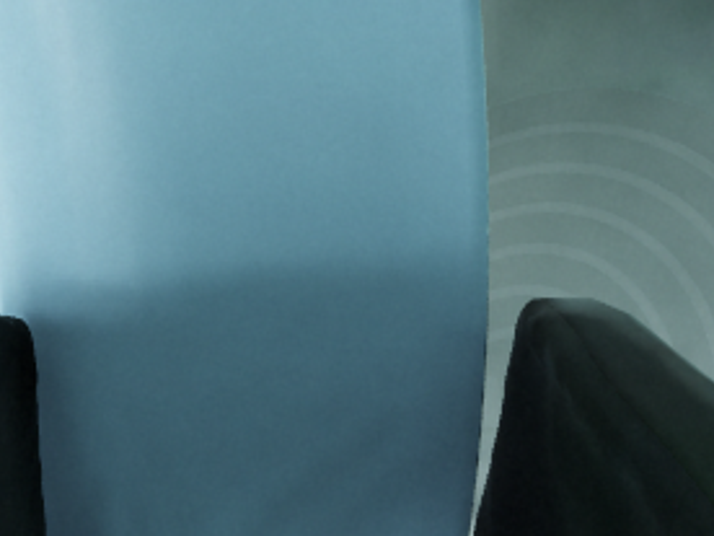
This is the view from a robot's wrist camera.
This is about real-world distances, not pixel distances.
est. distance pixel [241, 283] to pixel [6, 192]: 14 millimeters
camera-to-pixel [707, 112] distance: 207 millimeters
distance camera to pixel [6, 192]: 69 millimeters
